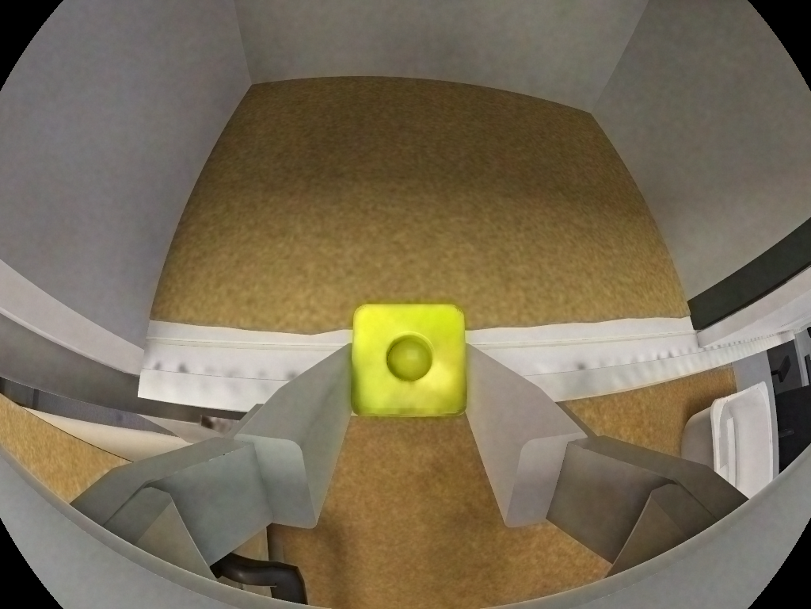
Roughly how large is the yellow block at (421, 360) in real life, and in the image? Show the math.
Actual size ≈ 3.3 cm
Edges: (351, 360), (465, 360)
Size in pixels = 465 - 351 = 114 px
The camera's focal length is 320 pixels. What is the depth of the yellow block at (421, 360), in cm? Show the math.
Depth = focal length · actual size / size in pixels = 320 · 3.3 / 114 = 9.3 cm
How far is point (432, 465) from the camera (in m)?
0.378
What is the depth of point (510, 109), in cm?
30.9
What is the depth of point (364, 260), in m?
0.207
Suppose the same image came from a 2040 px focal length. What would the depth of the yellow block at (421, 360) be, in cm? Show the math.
Depth = focal length · actual size / size in pixels = 2040 · 3.3 / 114 = 59.1 cm
